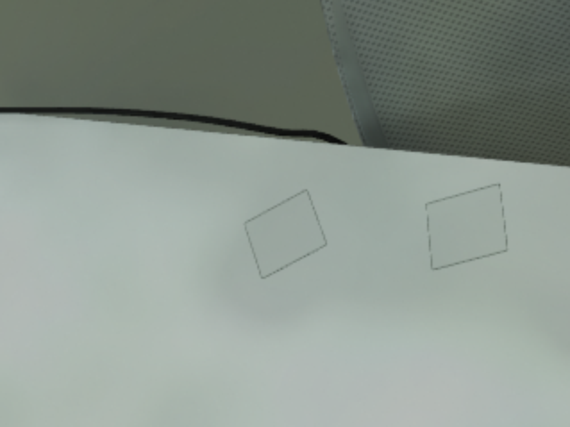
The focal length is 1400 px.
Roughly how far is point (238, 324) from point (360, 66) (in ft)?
0.622

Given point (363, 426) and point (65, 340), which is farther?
point (65, 340)

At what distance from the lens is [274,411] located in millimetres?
885

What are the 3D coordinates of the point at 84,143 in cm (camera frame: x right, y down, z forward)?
(-15.4, -5.3, 108.5)

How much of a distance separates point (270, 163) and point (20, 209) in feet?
0.706

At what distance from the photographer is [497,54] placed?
947 millimetres

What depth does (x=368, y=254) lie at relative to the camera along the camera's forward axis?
913 mm

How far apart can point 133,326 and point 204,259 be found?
67mm

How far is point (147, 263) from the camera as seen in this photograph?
3.266 feet

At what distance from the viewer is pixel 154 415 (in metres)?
0.926

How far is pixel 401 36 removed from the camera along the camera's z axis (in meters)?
0.928

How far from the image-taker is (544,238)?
2.820 ft

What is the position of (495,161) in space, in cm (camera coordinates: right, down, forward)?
(13.6, -3.3, 90.4)

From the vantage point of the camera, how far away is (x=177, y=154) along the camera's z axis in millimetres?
1035

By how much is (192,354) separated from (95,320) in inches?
3.59

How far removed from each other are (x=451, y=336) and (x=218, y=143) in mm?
258

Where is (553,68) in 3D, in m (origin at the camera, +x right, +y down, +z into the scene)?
(0.182, -0.098, 0.956)

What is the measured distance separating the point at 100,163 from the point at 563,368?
16.38 inches

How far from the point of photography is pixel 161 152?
1043mm
